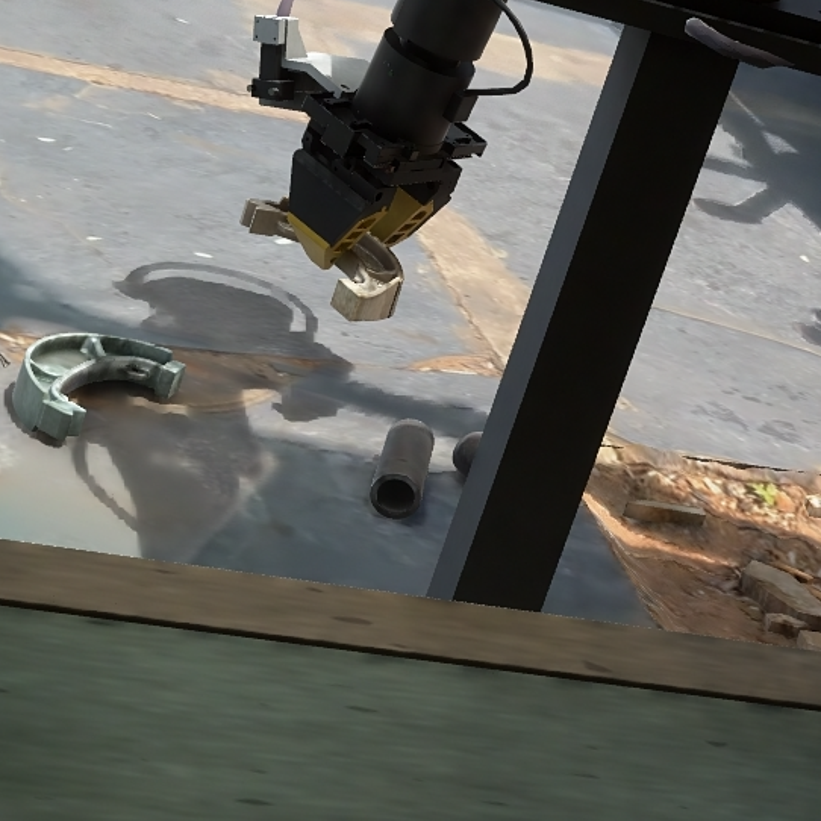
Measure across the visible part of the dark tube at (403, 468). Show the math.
Real size ≈ 2.7 cm
Endpoints: (379, 463), (426, 474)
Size in pixels = √((426 - 379)² + (474 - 463)²) = 48 px
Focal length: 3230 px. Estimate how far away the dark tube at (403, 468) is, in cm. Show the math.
Distance = focal length · real size / size in pixels = 3230 · 2.7 / 48 = 181.7 cm
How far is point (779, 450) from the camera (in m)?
2.023
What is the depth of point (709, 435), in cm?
201.0
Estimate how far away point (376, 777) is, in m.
1.171
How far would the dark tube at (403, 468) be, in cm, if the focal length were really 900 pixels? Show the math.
Distance = focal length · real size / size in pixels = 900 · 2.7 / 48 = 50.6 cm
